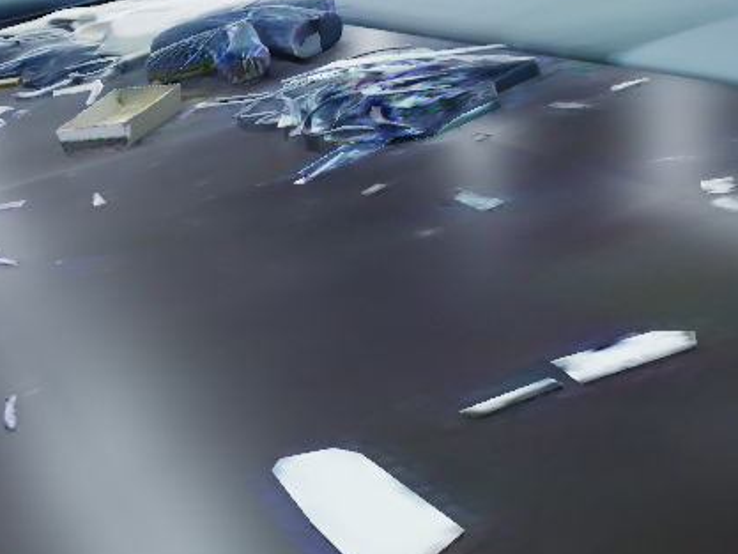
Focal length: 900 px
Prompt: Could you check which is nearer to the camera, the surface at (206, 262) or the paper snippet at (632, 351)? Format: JSON
Response: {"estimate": "paper snippet at (632, 351)"}

Prompt: distance camera the oblong paper scrap at (354, 512)
Report lengths in centimetres. A rough figure will do. Format: JSON
Response: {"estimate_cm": 48}

Prompt: Seen from the camera, which is farther off, the surface at (515, 544) or the surface at (707, 124)? Format: JSON
Response: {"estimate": "surface at (707, 124)"}

Prompt: camera to the surface at (123, 443) longer than camera to the surface at (307, 39)? Format: JSON
Response: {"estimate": false}

Prompt: Would the surface at (349, 416) be more than 130 centimeters from the camera in this shot? Format: JSON
Response: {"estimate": false}

Prompt: How far does the surface at (317, 353) lie from the point of view of this shot in centimetres? A rough figure will do. Format: JSON
Response: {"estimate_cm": 64}

